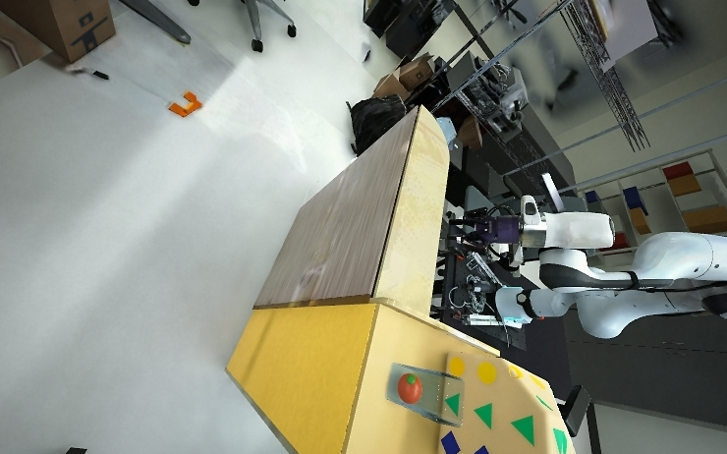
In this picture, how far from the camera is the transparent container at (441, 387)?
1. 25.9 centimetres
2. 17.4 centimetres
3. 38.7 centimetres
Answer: 3. 38.7 centimetres
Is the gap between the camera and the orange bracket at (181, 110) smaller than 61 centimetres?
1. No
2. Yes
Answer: 1. No
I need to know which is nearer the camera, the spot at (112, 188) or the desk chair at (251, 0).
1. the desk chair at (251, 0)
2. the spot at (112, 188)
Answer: 2. the spot at (112, 188)
